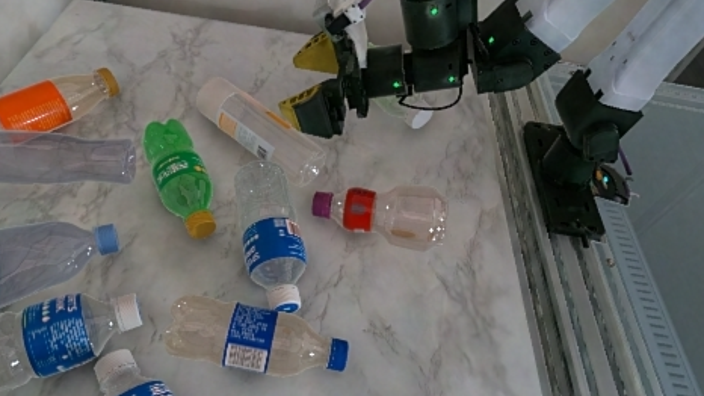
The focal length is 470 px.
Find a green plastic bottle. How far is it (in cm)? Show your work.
Location: (169, 145)
Opposite edges: (154, 179), (202, 159)
Size in pixels = √((202 − 154)² + (179 − 159)²) = 52 px
True size ≈ 5.7 cm
Depth = focal length × true size ÷ size in pixels = 470 × 5.7 ÷ 52 = 51.5 cm
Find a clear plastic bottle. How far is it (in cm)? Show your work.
Location: (284, 141)
Opposite edges: (222, 103), (318, 173)
Size in pixels = √((318 − 222)² + (173 − 103)²) = 119 px
True size ≈ 15.2 cm
Depth = focal length × true size ÷ size in pixels = 470 × 15.2 ÷ 119 = 60.0 cm
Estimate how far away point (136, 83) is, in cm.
68.2
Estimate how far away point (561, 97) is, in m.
0.579
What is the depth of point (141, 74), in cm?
69.6
